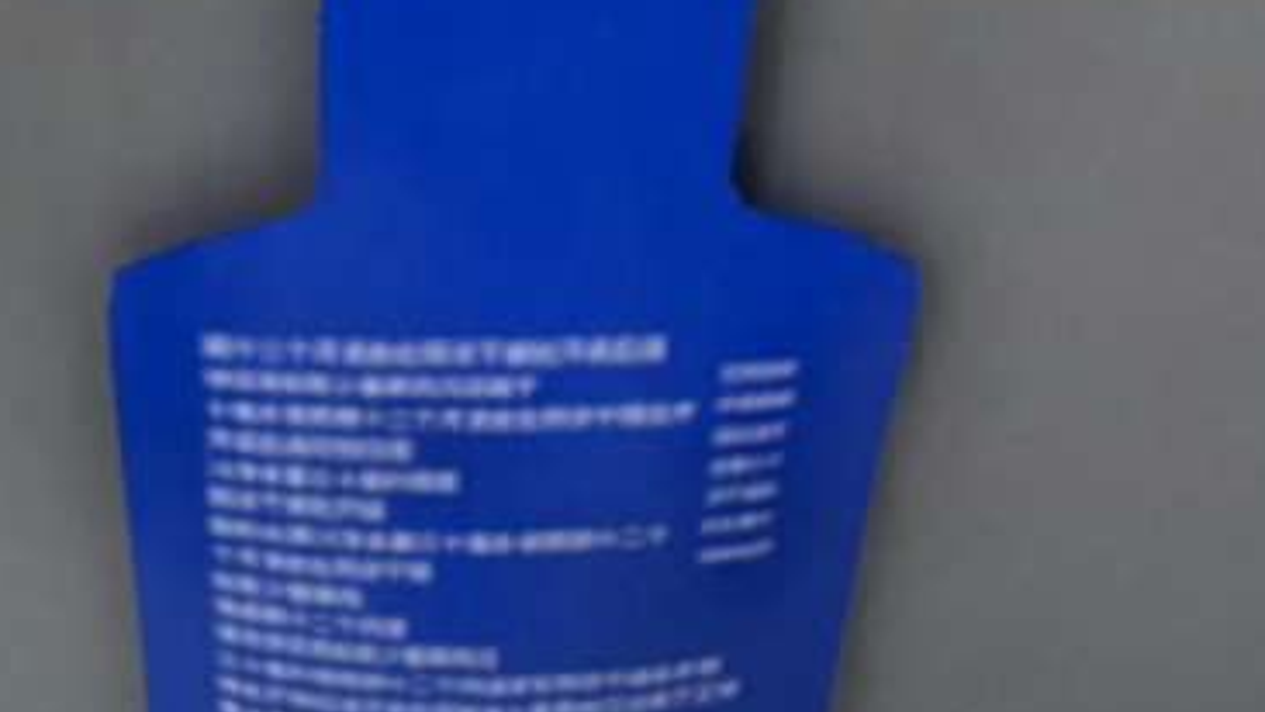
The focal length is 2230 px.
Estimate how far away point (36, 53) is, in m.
0.17
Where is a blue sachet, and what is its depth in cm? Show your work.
Position in the image: (502, 489)
Edges: (121, 446), (870, 493)
Size in pixels = √((870 − 121)² + (493 − 446)²) = 750 px
True size ≈ 6.5 cm
Depth = focal length × true size / size in pixels = 2230 × 6.5 / 750 = 19.3 cm
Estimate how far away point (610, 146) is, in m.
0.17
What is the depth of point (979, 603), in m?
0.21
